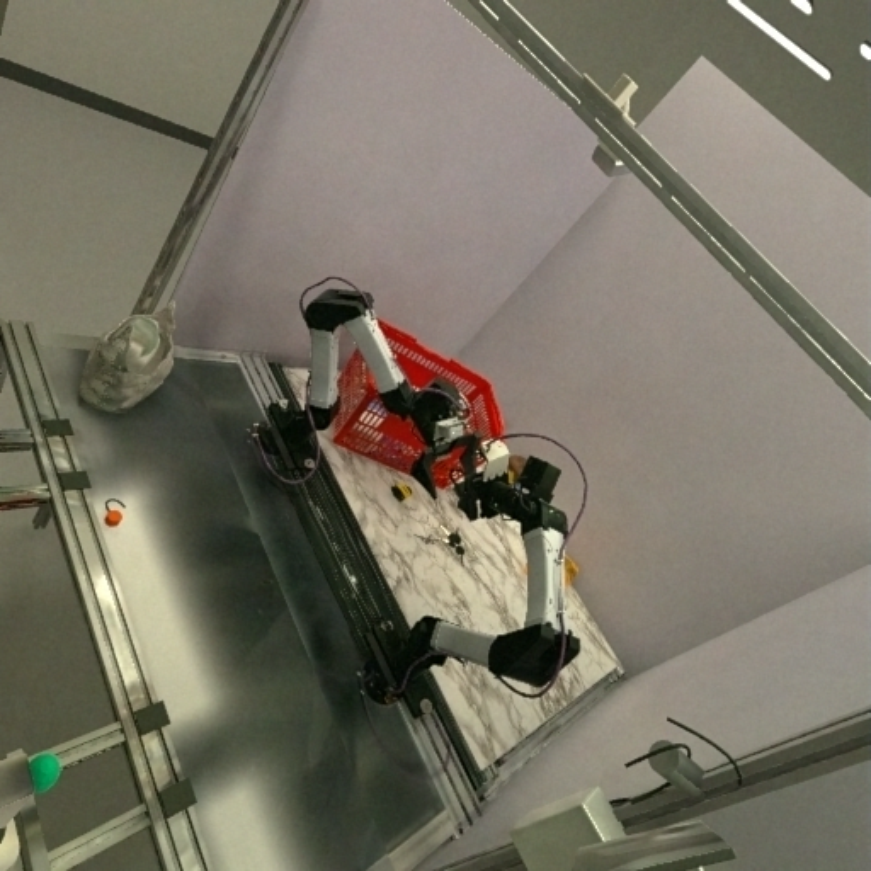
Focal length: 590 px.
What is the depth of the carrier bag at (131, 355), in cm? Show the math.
True size ≈ 15.6 cm
Edges: (111, 326), (155, 389)
Size in the image = √((155 - 111)² + (389 - 326)²) = 77 px
Distance from the camera = focal length × true size / size in the image = 590 × 15.6 / 77 = 119.5 cm
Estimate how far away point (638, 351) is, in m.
1.72
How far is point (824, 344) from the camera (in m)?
0.53
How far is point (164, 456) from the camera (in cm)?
121.8
